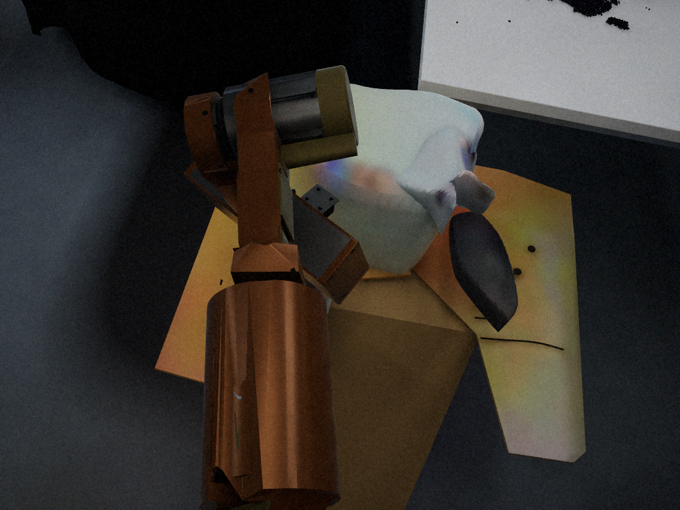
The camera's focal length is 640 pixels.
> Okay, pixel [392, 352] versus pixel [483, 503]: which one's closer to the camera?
Pixel [392, 352]
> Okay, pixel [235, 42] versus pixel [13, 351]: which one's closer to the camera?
Pixel [13, 351]
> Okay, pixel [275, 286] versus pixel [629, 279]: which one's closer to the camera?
Pixel [275, 286]
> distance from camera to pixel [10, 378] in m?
1.23m
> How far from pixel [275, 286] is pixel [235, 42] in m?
1.33m
